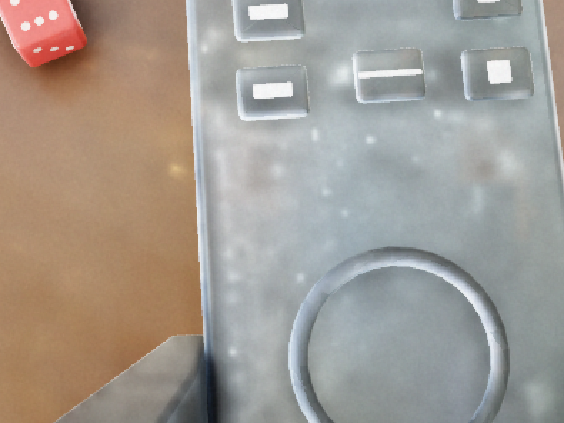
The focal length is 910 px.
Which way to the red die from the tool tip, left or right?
left
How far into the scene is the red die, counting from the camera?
190 mm
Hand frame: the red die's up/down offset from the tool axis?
up: 29 mm
